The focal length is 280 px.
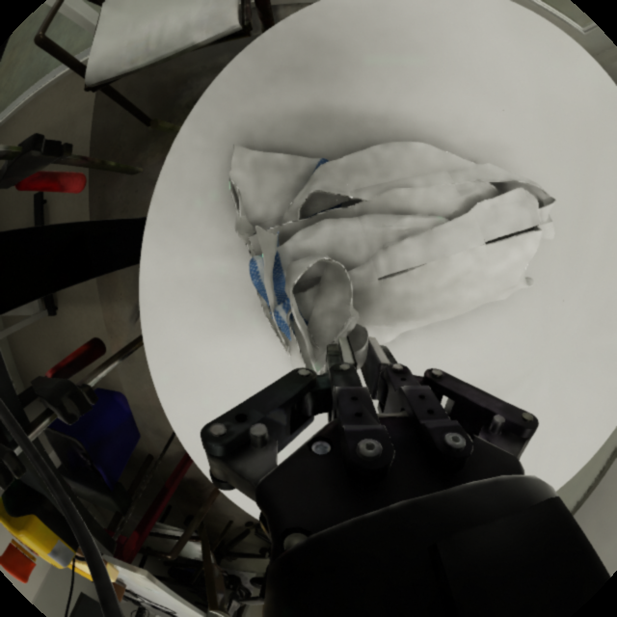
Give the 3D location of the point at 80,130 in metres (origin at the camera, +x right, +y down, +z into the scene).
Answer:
(-0.992, -0.774, 0.745)

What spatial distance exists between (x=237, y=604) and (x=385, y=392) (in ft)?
6.498

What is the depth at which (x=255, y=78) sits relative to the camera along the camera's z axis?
0.570 ft

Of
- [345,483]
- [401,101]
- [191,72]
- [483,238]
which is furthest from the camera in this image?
[191,72]

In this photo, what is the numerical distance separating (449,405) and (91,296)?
1328mm

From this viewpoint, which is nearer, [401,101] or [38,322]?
[401,101]

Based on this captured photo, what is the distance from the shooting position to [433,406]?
0.283 feet

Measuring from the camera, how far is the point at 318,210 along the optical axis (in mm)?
194

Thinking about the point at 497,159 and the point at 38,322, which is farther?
the point at 38,322

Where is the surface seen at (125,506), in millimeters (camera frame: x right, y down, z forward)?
(-840, 911, 857)

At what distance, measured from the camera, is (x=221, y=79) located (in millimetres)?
173

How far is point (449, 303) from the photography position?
18.5 cm

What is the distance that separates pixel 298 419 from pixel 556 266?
301 millimetres

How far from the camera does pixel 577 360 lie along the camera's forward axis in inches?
9.65

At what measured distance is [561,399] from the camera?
10.37 inches

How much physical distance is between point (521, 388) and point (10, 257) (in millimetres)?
562

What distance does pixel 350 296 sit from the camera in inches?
6.16
